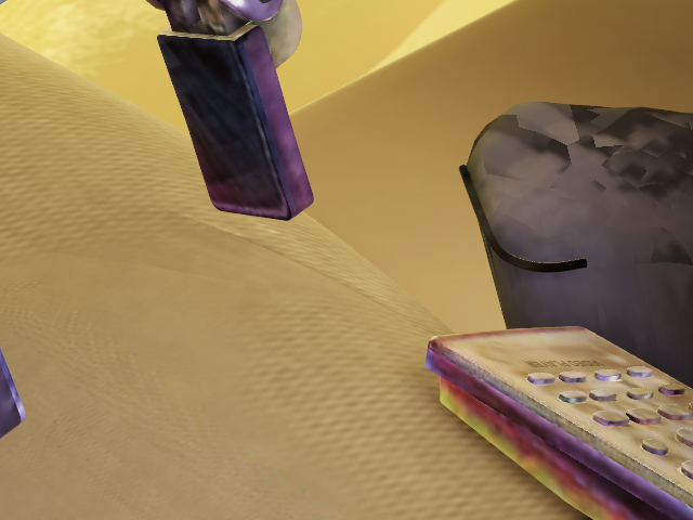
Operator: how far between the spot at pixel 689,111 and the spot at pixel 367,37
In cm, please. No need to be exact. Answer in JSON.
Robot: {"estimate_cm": 86}
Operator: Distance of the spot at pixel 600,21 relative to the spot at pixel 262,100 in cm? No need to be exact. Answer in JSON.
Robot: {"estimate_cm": 67}
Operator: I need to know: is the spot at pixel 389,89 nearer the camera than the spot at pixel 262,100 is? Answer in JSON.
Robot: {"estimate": false}
